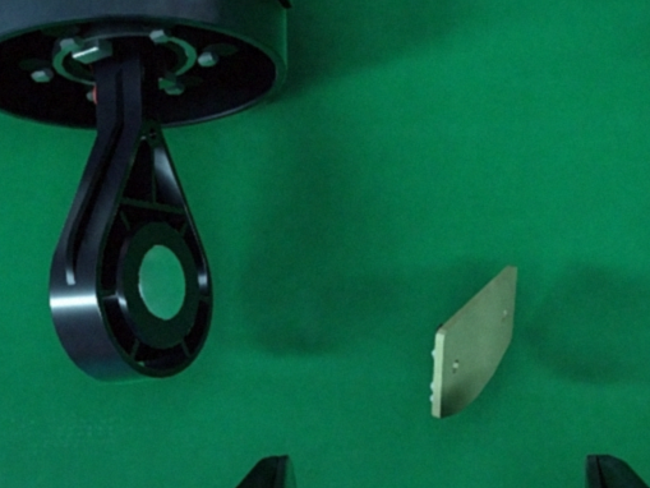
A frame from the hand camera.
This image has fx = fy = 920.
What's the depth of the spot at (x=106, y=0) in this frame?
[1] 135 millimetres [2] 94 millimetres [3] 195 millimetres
[1] 135 millimetres

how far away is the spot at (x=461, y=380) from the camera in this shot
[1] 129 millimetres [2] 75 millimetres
[1] 129 millimetres

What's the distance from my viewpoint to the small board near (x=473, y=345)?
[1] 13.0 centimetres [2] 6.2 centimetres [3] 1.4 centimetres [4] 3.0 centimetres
[1] 13.0 centimetres

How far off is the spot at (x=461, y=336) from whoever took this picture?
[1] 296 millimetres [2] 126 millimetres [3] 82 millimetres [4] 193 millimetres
[2] 126 millimetres

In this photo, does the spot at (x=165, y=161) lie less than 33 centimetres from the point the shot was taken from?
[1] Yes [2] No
[1] Yes

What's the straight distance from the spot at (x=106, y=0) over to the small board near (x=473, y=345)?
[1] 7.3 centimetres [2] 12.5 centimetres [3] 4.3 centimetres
[1] 7.3 centimetres

